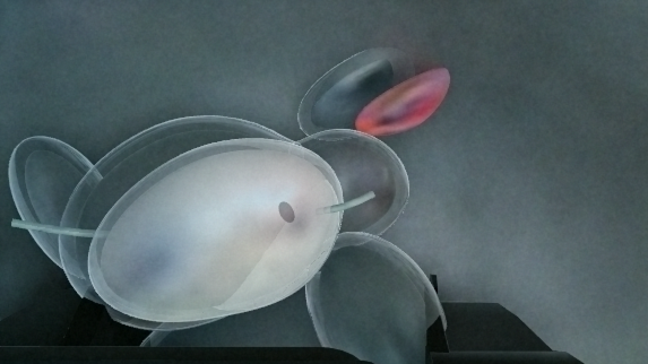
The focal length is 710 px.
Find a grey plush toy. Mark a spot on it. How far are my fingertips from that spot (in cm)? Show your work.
Where the fingertips would meet: at (280, 333), depth ≈ 10.9 cm
Grey plush toy: at (222, 213), depth ≈ 7.7 cm
Forward = object depth − fingertip depth = 7.7 − 10.9 = -3.2 cm
Right of the fingertips ≈ -0.3 cm
Down from the fingertips ≈ -1.9 cm
Straight-line distance = √(forward² + right² + down²) = √((-3.2)² + (-0.3)² + (-1.9)²) = 3.7 cm
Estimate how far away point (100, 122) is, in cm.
9.7
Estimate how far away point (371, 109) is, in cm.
9.6
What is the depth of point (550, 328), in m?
0.11
